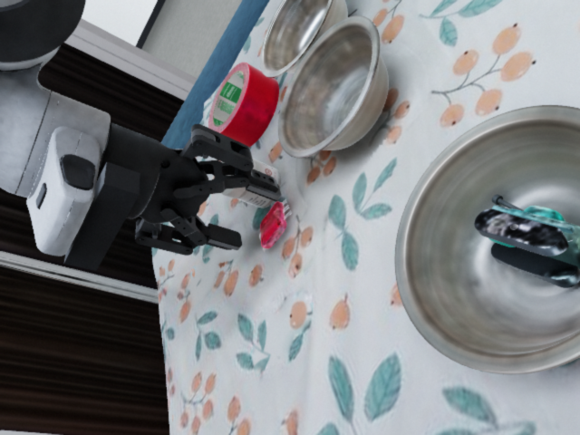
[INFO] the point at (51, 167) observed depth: 338 mm.
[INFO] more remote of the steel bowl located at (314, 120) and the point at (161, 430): The point at (161, 430).
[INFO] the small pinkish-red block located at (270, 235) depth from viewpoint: 483 mm.
